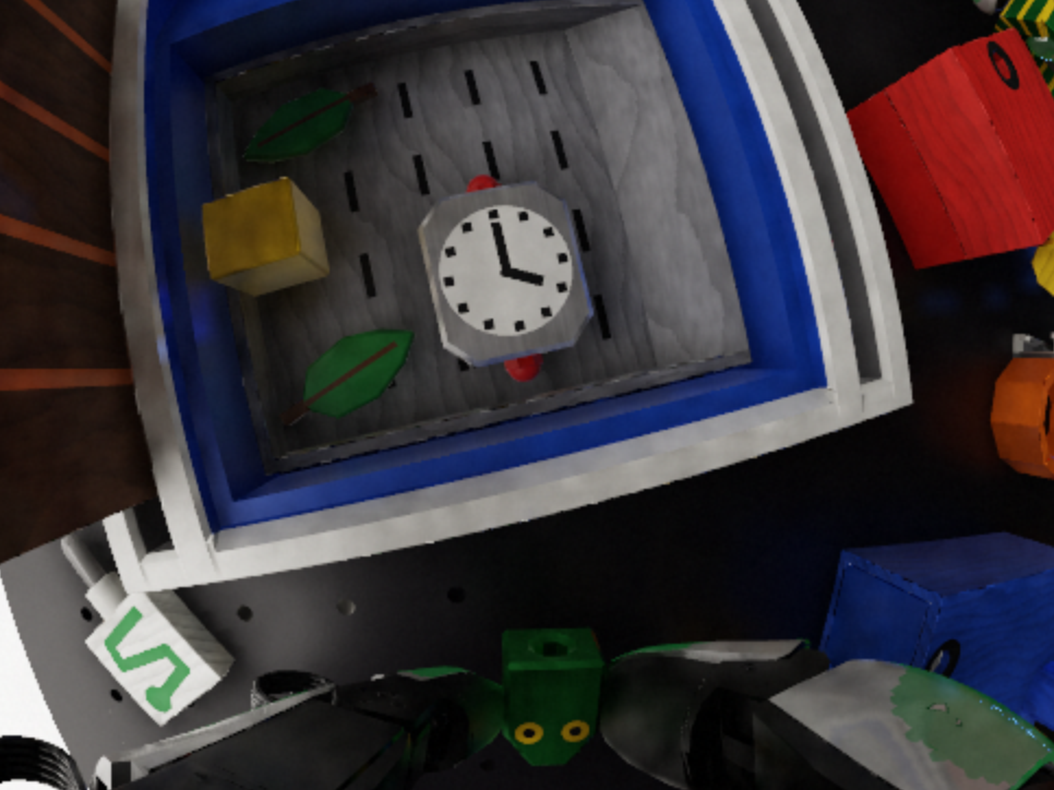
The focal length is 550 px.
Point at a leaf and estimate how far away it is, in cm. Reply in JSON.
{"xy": [356, 361], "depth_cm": 11.1}
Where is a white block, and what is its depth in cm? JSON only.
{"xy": [173, 671], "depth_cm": 12.0}
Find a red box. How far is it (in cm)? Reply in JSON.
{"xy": [956, 129], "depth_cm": 9.5}
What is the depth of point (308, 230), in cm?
9.9
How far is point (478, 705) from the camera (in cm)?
9.4
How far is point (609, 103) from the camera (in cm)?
11.2
